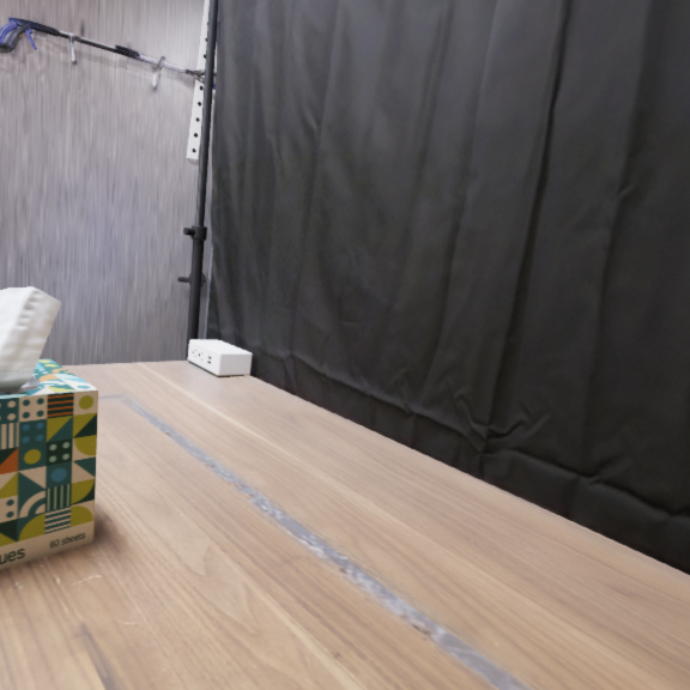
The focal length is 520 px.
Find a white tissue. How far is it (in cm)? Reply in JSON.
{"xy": [0, 345], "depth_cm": 36.2}
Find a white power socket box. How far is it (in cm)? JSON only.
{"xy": [216, 355], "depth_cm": 98.1}
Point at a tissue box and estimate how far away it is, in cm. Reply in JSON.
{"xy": [35, 468], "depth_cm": 37.4}
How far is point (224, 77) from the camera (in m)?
1.080
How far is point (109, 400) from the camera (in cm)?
77.6
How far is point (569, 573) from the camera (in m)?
0.445
